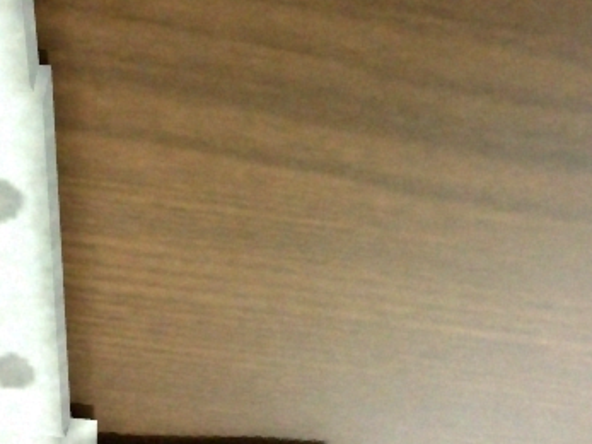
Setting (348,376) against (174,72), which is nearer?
(174,72)

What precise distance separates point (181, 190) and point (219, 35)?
2.9cm

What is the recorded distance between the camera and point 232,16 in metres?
0.15

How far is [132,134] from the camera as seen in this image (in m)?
0.16

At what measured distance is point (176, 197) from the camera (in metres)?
0.16

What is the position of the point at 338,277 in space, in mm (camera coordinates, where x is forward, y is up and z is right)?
(166, -10, 8)

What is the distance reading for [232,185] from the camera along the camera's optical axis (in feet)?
0.52

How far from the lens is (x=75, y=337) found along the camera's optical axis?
0.569 feet

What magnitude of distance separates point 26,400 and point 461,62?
0.341ft

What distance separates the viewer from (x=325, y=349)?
6.81 inches

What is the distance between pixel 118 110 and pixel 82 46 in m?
0.01

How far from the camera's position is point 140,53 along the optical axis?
0.491 feet

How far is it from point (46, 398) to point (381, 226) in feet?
0.24

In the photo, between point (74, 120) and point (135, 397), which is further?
point (135, 397)

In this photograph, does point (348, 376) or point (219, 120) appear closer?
point (219, 120)

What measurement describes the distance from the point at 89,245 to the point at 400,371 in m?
0.07

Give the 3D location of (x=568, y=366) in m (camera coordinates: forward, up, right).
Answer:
(0.173, -0.028, 0.053)

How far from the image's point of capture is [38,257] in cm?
16.0

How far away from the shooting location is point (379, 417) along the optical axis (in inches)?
7.07

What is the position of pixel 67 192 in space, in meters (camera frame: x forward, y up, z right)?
(0.160, 0.005, -0.041)

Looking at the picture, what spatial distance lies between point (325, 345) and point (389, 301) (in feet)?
0.05
